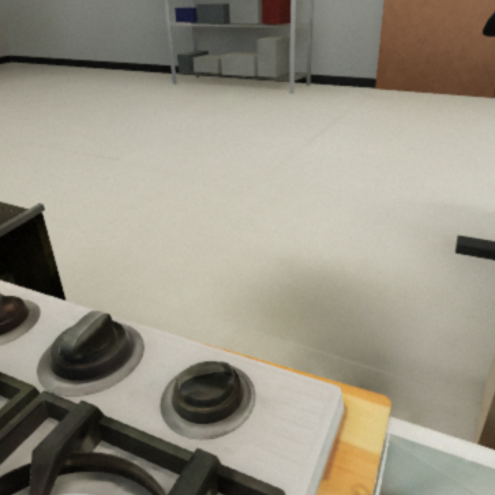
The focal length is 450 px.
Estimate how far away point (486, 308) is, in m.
1.22
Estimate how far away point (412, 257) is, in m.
1.46
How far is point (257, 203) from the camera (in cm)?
182.9
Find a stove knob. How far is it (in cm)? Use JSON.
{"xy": [202, 392], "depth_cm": 22.8}
